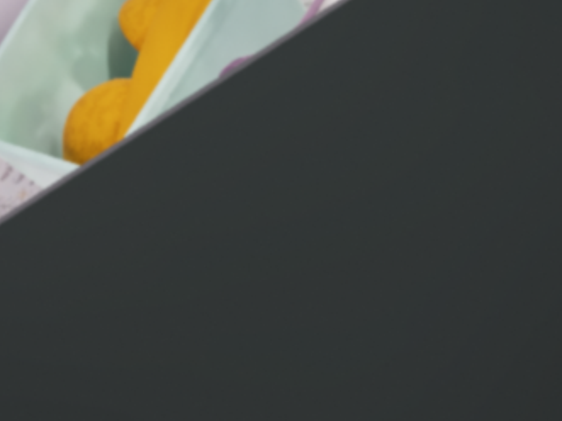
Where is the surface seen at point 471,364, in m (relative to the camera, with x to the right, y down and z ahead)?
(0.123, 0.100, 2.953)

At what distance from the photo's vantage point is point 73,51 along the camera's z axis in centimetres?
411.0

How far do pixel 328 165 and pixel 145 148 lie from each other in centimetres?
12.3

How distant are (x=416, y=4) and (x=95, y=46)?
142.1 centimetres

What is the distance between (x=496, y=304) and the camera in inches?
115.02

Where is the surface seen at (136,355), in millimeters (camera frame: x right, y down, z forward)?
(-91, 92, 2866)

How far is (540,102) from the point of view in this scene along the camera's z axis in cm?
281.0

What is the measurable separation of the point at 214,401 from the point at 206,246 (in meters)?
0.138

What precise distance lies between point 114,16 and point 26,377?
4.305ft

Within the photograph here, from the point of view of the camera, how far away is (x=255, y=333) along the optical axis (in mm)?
2881

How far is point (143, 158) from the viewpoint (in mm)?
2752

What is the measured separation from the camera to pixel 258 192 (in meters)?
2.798

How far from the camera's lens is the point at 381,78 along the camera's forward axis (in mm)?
2760

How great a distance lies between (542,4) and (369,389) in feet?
1.059

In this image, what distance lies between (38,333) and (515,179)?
0.314 meters

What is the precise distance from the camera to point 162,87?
392.3 centimetres

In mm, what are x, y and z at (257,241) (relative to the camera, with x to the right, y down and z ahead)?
(-15, 20, 2826)

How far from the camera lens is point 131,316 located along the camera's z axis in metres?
2.841
